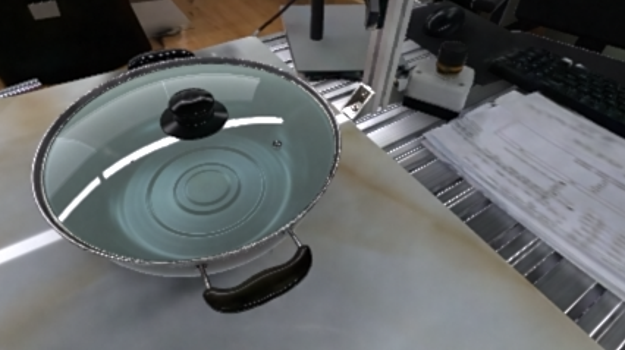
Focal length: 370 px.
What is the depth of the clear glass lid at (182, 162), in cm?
31.6
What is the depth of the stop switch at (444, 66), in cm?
48.4
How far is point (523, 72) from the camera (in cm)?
56.0
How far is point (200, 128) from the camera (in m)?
0.322
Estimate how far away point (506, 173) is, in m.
0.428
